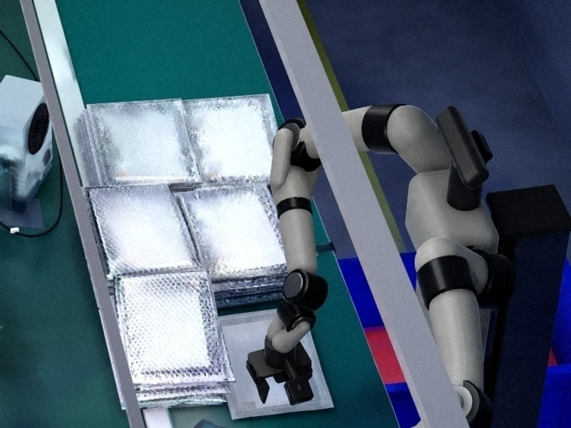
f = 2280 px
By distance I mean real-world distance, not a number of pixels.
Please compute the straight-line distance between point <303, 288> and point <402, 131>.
Roughly 0.33 m in a straight line.
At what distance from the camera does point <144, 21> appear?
Point <144, 21> sits about 5.08 m away.
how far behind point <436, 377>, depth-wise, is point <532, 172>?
Depth difference is 2.84 m.
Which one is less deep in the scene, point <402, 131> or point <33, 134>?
Point <402, 131>.
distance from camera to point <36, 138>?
Somewhere near 4.54 m.
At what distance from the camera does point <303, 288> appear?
Point <303, 288> sits about 3.98 m away.
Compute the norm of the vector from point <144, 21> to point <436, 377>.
Somewhere around 2.17 m.
